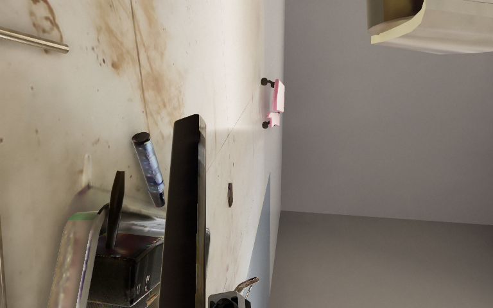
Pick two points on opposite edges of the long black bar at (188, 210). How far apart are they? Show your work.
True size ≈ 3.6 cm
Edges: (166, 210), (205, 210)
Size in pixels = 205 - 166 = 39 px
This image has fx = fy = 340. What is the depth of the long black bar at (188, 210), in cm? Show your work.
Depth = focal length * true size / size in pixels = 340 * 3.6 / 39 = 31.4 cm
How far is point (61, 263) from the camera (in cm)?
34.7
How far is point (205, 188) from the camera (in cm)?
32.8
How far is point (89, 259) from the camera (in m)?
0.33
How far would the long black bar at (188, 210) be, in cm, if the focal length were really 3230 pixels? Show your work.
Depth = focal length * true size / size in pixels = 3230 * 3.6 / 39 = 298.2 cm
